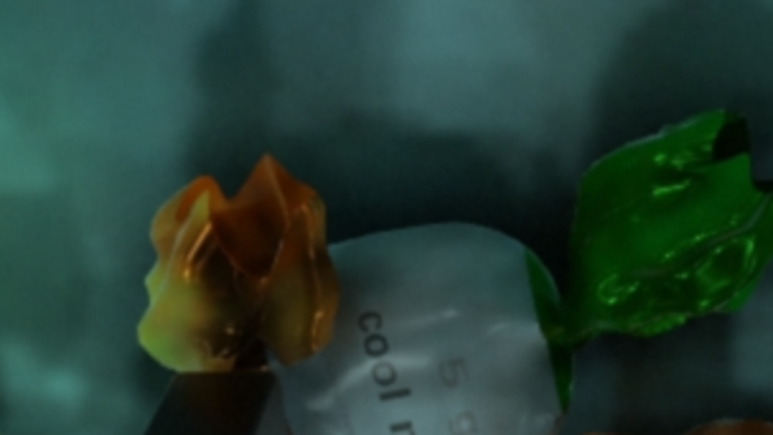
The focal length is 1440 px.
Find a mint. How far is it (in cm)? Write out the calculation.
Position in the image: (436, 362)
Edge pixels: (145, 350), (754, 288)
Span in the image = √((754 − 145)² + (350 − 288)²) = 612 px
Physical span ≈ 4.5 cm
Depth = focal length × physical span ÷ span in the image = 1440 × 4.5 ÷ 612 = 10.6 cm
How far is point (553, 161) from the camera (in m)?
0.111
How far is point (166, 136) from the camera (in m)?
0.110
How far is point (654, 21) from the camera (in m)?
0.106
